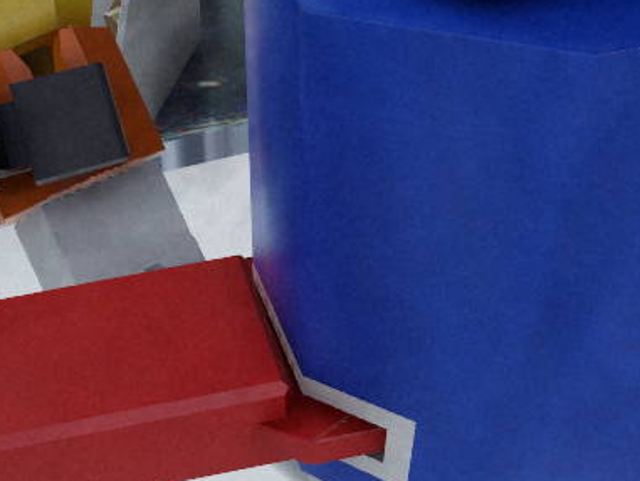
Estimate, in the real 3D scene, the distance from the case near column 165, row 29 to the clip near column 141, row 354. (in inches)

11.6 inches

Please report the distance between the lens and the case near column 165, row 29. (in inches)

13.6 inches

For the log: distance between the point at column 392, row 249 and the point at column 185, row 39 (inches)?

13.5 inches

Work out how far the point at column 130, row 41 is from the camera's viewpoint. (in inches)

11.6 inches

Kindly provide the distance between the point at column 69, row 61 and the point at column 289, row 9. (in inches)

3.8 inches

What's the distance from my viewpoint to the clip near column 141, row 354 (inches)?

3.1 inches

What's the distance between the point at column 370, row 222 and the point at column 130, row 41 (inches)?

10.1 inches

